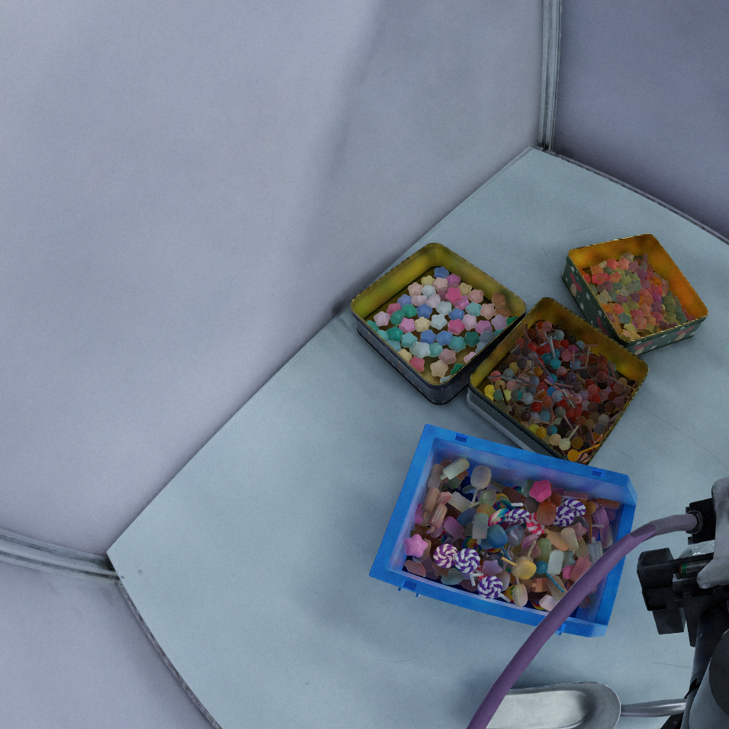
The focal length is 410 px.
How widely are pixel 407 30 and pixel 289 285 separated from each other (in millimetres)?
370

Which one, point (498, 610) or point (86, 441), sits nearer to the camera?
point (498, 610)

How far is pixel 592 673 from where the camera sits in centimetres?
30.9

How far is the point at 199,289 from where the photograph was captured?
42.5 centimetres

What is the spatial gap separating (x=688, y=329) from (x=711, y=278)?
174 mm

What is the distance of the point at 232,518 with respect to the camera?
0.488 m

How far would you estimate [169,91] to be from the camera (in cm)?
27.3

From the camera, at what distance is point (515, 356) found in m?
0.502

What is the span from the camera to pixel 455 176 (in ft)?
2.126

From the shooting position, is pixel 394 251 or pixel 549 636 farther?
pixel 394 251

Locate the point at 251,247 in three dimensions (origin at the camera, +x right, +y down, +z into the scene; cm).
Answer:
(-13.0, -13.3, 44.5)

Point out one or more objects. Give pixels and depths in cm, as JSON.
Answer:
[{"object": "silver metal scoop", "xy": [593, 714], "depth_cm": 27.9}]

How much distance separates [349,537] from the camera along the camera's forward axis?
0.450 meters

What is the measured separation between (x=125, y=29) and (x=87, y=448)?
437 mm

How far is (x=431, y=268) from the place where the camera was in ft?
2.031

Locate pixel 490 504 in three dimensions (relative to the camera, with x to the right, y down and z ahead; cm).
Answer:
(12.5, 14.1, 38.1)

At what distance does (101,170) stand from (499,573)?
51.7 cm
